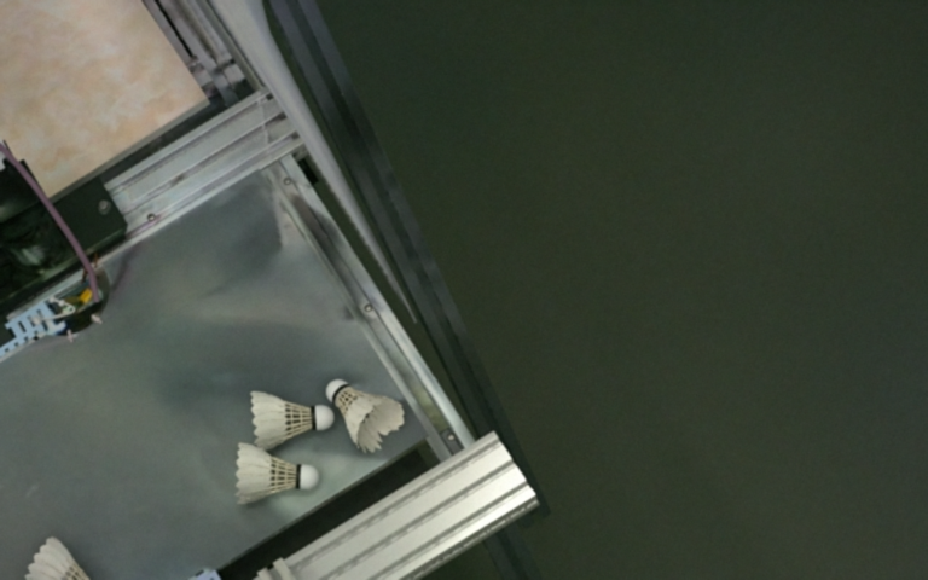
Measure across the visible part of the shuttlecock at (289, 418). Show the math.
True size: about 8.9 cm
Endpoints: (252, 421), (333, 415)
Size in pixels = sqrt((333 - 252)^2 + (421 - 415)^2) = 81 px
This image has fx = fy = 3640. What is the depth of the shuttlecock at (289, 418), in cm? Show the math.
Depth = focal length * true size / size in pixels = 3640 * 8.9 / 81 = 400.0 cm
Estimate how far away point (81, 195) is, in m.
4.084
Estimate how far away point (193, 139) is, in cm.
411.9
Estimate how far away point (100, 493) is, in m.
3.953
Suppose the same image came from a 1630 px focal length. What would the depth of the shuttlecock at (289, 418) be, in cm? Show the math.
Depth = focal length * true size / size in pixels = 1630 * 8.9 / 81 = 179.1 cm
